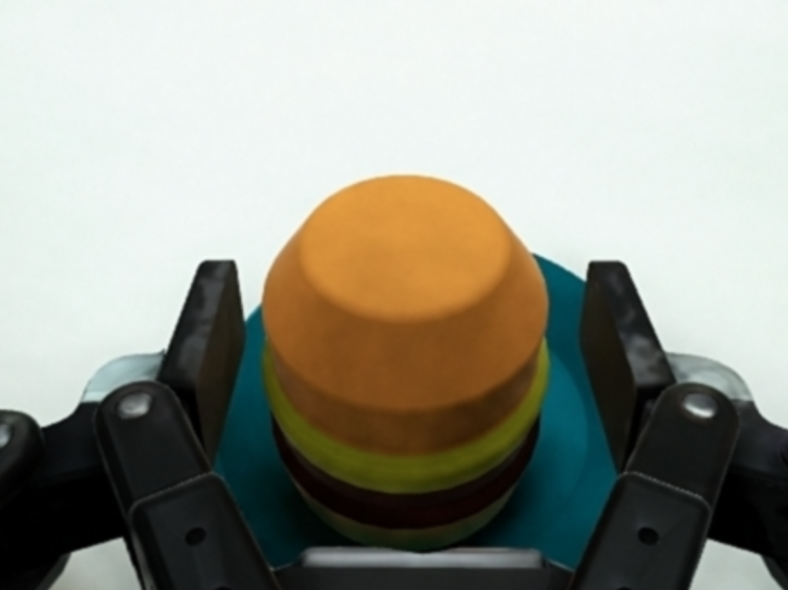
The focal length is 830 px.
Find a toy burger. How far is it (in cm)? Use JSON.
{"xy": [438, 403], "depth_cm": 12.6}
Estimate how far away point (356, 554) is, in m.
0.103
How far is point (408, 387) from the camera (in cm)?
12.5
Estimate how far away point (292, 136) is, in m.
0.265
